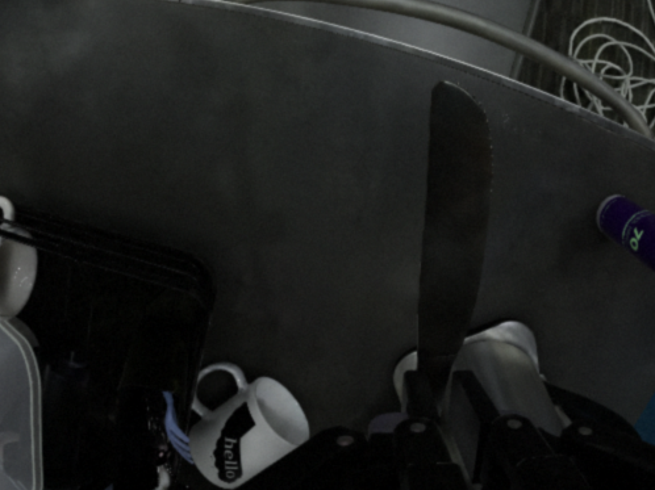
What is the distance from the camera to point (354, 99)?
0.431 metres

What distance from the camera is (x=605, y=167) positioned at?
17.92 inches

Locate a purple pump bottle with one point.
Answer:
(625, 225)

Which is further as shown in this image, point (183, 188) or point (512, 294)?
point (512, 294)

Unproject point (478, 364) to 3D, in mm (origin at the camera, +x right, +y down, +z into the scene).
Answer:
(149, 117, 466)

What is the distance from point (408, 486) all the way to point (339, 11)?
1269 mm

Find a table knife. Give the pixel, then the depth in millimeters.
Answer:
(466,167), 117 millimeters

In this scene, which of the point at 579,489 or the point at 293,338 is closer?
the point at 579,489

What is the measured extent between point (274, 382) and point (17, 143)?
37.4 cm

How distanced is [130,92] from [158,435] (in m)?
0.310

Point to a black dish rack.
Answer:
(141, 273)

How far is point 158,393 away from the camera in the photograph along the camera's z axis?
1.375 ft

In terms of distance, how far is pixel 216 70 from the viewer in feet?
1.372

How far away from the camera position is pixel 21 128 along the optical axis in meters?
0.425

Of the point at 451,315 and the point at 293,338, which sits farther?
the point at 293,338

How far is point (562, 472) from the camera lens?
0.085 metres

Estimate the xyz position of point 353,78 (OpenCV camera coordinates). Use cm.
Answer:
(2.2, -14.8, 42.4)

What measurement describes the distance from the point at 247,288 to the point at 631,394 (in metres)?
0.522

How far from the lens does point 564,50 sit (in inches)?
47.70

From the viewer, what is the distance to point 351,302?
50.2 centimetres
